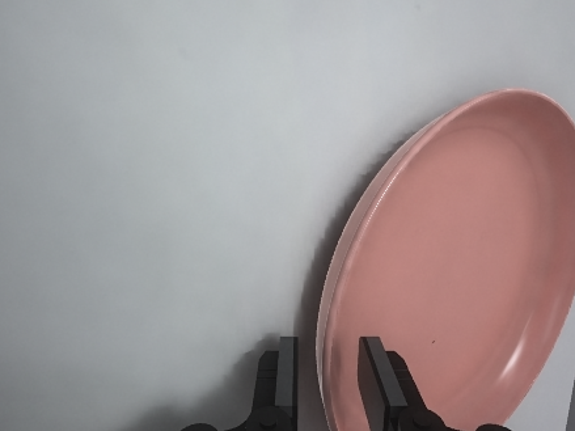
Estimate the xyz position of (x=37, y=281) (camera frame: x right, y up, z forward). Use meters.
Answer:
(-0.071, -0.018, 0.115)

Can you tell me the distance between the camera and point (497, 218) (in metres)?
0.227

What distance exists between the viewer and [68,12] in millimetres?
103

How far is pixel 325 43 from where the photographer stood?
0.478ft

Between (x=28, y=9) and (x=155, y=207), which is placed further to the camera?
(x=155, y=207)

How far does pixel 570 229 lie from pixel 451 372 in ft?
0.374

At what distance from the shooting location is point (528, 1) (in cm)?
20.2

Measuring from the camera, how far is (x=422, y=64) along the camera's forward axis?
17.4 cm

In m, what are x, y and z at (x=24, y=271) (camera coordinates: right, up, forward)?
(-0.073, -0.016, 0.113)

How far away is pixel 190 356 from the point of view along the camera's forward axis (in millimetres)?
149

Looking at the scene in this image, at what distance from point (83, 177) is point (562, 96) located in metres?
0.264

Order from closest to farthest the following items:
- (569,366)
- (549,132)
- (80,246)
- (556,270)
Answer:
(80,246) < (549,132) < (556,270) < (569,366)

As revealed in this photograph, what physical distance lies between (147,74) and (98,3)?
21 millimetres

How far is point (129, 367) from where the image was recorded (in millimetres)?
137

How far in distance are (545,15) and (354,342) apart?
0.650 feet

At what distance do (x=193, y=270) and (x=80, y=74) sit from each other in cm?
6.9

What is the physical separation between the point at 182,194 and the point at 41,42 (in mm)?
55

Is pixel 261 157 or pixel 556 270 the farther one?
pixel 556 270

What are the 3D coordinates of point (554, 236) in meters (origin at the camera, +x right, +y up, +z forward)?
(0.167, -0.013, 0.254)

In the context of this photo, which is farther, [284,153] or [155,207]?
[284,153]

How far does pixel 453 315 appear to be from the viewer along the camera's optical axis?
0.227 m

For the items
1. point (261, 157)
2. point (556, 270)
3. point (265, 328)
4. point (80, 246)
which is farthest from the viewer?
point (556, 270)

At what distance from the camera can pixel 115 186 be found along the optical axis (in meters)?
0.120
